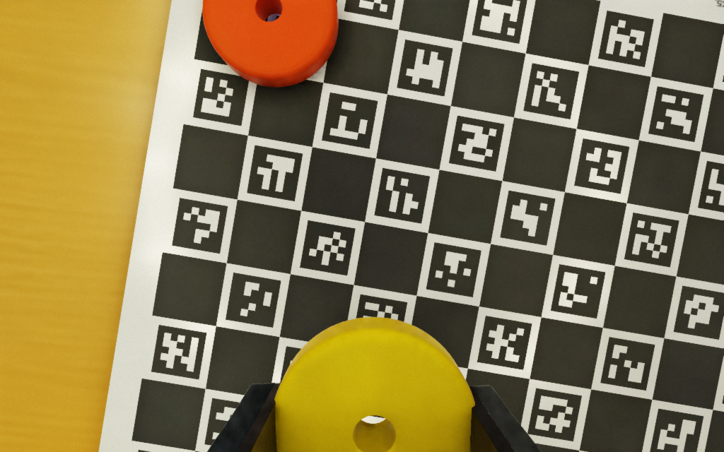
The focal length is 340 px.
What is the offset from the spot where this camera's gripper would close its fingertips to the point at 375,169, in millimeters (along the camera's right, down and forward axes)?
(2, -60, 35)

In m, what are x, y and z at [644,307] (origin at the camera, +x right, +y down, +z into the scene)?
(0.089, 0.026, 0.107)

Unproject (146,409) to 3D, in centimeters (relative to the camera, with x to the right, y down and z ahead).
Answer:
(-6.7, 5.7, 10.6)

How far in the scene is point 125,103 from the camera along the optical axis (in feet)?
0.379

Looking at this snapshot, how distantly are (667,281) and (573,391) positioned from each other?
0.150 feet

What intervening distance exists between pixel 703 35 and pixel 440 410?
0.453 ft

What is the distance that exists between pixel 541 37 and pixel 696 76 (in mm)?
50

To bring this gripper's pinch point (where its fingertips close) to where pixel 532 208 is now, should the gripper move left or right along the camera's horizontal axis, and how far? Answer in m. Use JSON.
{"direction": "right", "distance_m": 0.051}

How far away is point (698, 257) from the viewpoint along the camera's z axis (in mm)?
107

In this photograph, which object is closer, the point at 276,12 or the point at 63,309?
the point at 276,12

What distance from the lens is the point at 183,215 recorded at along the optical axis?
4.11 inches

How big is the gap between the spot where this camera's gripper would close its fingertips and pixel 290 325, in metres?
0.045

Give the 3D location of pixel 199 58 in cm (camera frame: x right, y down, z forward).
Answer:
(-5.0, -5.1, 10.3)

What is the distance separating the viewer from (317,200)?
0.344 feet

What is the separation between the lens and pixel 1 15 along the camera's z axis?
0.113 metres

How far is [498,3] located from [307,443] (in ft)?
0.416

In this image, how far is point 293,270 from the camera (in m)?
0.105

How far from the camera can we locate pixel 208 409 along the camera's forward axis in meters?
0.106

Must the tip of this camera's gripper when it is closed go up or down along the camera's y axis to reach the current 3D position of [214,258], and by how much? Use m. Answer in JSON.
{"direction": "up", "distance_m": 0.032}

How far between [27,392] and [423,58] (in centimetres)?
18.4

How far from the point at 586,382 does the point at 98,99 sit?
0.186 meters

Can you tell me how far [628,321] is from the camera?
10.7cm

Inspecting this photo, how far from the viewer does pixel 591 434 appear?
0.108 metres
